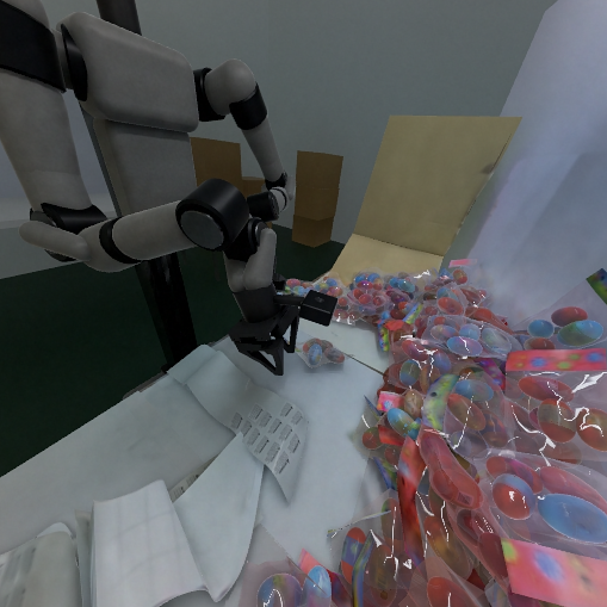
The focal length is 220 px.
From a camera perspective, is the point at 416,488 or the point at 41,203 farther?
the point at 41,203

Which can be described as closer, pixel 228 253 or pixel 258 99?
pixel 228 253

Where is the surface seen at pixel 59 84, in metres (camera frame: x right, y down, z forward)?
(-0.327, -0.297, 0.295)

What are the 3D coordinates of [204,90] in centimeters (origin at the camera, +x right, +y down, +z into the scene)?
(-22.6, -49.8, 50.3)

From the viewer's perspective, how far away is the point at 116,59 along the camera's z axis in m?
0.37

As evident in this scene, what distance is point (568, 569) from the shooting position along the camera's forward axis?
0.16 metres

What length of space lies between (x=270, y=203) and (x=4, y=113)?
35.9 cm

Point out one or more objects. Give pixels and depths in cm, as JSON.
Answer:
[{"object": "toy egg packet", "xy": [317, 598], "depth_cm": 21.2}, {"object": "cardboard box", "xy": [417, 225], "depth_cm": 71.8}]

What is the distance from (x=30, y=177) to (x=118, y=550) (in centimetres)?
45.3

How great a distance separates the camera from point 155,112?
1.428 feet

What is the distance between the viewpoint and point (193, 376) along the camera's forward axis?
41.9cm

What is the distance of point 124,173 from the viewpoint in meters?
0.46

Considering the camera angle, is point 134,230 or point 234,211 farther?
point 134,230

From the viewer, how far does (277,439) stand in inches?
13.04

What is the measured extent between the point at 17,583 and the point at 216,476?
17.3cm

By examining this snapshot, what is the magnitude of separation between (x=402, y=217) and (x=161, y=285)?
830mm

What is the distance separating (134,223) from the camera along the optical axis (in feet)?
0.89

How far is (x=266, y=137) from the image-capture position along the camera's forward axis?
1.927 feet
